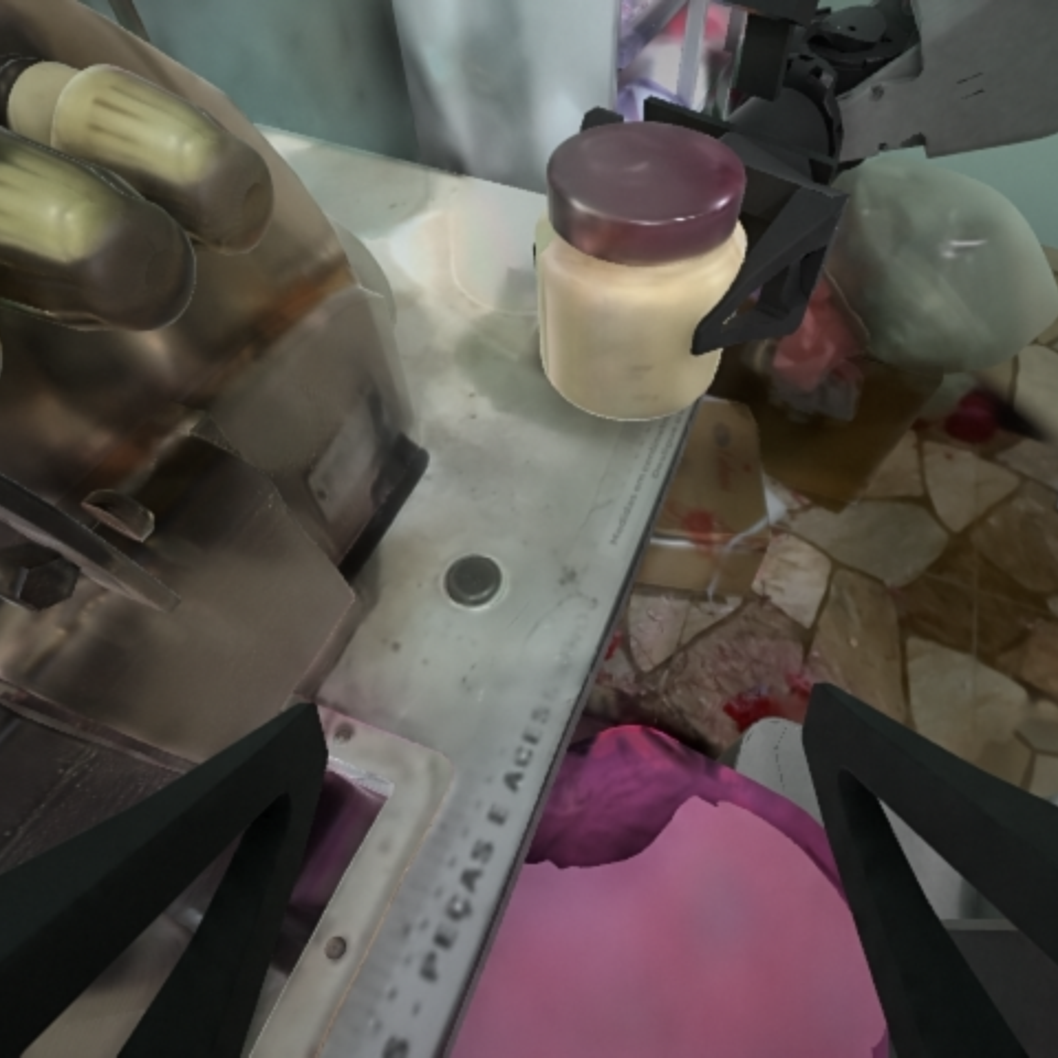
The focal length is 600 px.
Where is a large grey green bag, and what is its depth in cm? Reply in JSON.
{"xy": [918, 223], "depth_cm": 82.8}
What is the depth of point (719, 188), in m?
0.230
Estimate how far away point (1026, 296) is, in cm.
86.3
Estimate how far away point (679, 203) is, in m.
0.224
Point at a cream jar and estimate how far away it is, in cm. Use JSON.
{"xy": [605, 366], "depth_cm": 26.9}
